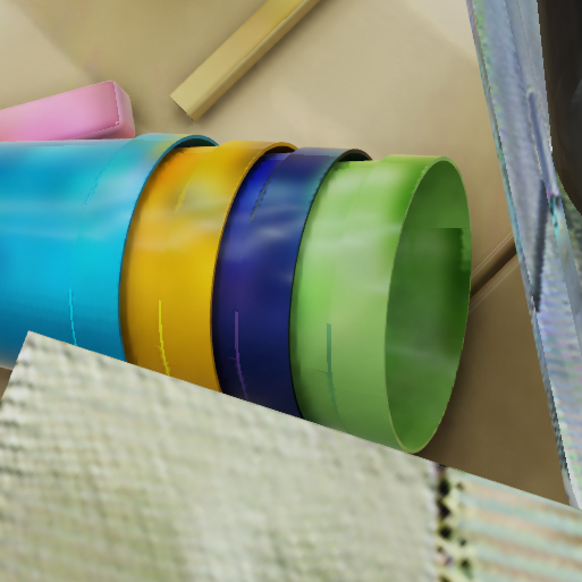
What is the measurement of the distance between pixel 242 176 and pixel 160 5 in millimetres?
150

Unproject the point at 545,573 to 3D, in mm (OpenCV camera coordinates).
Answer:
(43, 47, 223)

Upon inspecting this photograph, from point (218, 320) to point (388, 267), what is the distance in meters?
0.055

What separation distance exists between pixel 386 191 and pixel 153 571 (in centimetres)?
16.7

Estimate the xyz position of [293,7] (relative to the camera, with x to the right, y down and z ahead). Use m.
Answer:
(0.001, -0.107, 0.490)

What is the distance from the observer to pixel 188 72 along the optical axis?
1.659 feet

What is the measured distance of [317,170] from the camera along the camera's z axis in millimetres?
390

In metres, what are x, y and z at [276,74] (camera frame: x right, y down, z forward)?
(-0.006, -0.082, 0.497)

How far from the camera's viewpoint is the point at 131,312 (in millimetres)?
398

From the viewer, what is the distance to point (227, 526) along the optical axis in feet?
0.780

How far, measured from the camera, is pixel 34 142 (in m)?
0.445

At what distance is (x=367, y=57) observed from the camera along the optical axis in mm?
489

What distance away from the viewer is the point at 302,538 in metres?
0.234

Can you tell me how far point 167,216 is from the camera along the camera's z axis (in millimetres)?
395

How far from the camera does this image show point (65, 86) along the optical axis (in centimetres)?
51.7
